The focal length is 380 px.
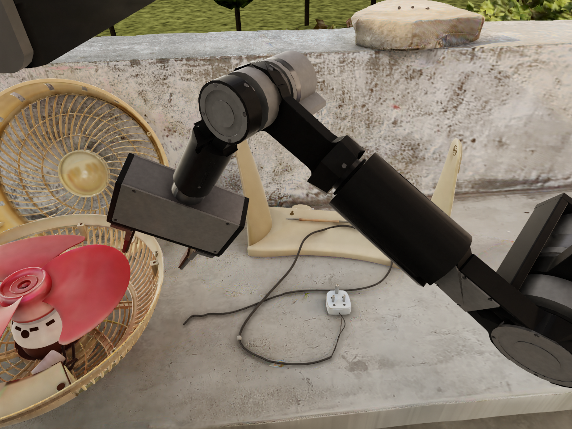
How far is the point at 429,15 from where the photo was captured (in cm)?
76.9

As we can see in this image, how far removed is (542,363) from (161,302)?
0.63 metres

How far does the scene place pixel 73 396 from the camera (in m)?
0.49

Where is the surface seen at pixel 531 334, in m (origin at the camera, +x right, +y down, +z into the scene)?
(0.196, 0.096, 0.303)

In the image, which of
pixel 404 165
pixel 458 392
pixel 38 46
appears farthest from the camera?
pixel 404 165

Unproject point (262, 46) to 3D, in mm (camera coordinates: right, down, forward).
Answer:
(-51, -360, 811)

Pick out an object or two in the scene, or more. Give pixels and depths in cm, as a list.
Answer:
- black power cord (258, 304): 72.2 cm
- tan stone (441, 22): 75.9 cm
- white plug (342, 301): 70.5 cm

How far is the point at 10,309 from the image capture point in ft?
1.73

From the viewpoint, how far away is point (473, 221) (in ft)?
3.03

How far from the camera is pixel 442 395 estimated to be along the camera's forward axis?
1.913 ft

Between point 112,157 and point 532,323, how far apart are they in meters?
0.85

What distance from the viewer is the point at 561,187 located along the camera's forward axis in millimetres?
1016

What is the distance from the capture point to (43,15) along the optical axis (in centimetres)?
6.8

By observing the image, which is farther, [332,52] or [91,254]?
[332,52]

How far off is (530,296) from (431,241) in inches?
4.17

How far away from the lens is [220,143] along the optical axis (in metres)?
0.34

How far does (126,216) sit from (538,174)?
101.8 cm

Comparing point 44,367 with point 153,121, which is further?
point 153,121
